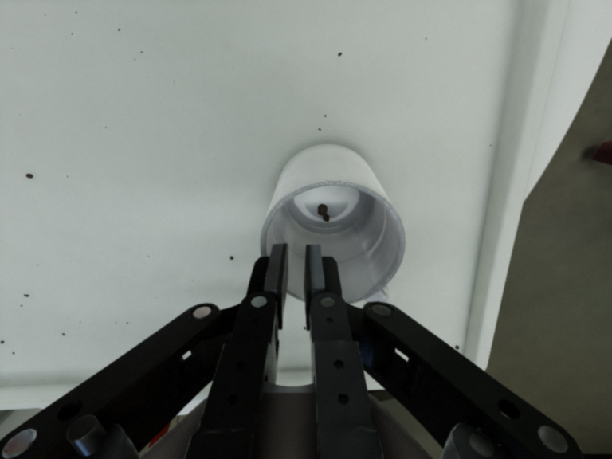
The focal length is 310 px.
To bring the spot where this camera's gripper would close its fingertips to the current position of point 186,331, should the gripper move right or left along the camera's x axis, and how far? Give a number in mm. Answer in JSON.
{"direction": "left", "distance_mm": 33}

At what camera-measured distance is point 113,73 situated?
220mm

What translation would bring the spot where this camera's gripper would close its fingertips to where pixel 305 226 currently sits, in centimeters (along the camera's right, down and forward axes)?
(0.4, -1.7, 11.0)

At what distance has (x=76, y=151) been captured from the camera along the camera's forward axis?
0.25m

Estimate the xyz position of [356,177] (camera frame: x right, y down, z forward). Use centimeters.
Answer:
(2.7, -2.8, 16.4)

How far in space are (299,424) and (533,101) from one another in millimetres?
237

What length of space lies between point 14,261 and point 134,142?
185mm

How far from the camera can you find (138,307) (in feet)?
1.04

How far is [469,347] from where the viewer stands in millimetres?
315

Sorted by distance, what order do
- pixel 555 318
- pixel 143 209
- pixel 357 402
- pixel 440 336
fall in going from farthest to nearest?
pixel 555 318 > pixel 440 336 > pixel 143 209 > pixel 357 402

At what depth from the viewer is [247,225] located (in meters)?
0.27

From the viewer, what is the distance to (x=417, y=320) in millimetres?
316

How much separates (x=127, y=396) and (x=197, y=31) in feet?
0.73

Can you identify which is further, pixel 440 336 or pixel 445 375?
pixel 440 336

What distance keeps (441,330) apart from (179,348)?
0.30m

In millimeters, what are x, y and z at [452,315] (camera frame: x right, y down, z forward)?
(149, 87, 312)

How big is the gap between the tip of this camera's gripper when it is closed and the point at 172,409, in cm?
7.9

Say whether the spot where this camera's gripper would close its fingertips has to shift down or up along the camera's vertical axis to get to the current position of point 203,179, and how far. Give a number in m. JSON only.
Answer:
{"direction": "up", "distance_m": 0.056}

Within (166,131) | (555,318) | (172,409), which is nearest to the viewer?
(172,409)

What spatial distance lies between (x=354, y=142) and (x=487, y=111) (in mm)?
99

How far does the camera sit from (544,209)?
3.350 ft

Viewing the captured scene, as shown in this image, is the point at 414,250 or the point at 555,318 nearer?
the point at 414,250

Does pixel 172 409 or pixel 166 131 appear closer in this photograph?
pixel 172 409

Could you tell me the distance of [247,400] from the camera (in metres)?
0.07

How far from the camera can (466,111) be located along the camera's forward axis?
8.89 inches

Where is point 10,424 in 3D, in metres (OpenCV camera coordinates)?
(-1.157, 0.763, 1.196)

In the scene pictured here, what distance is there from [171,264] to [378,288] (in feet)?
0.67
